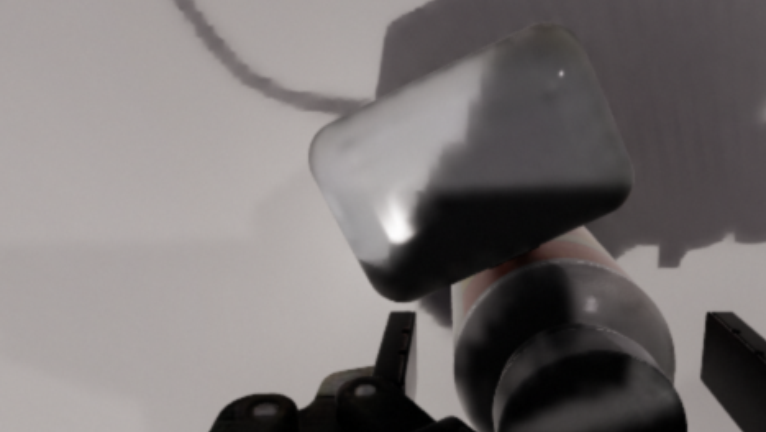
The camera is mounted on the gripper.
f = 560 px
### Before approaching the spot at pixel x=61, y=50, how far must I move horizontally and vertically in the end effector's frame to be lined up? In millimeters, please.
left by 162 millimeters; up by 81 millimeters

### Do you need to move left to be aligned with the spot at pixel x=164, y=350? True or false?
true

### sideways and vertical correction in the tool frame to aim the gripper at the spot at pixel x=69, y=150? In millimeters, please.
left by 164 millimeters; up by 47 millimeters

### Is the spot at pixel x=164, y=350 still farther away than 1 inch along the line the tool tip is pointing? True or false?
true

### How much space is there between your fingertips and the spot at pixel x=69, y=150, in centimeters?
around 17.6 centimeters

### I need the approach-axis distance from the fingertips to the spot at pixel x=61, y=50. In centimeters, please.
around 4.2 centimeters

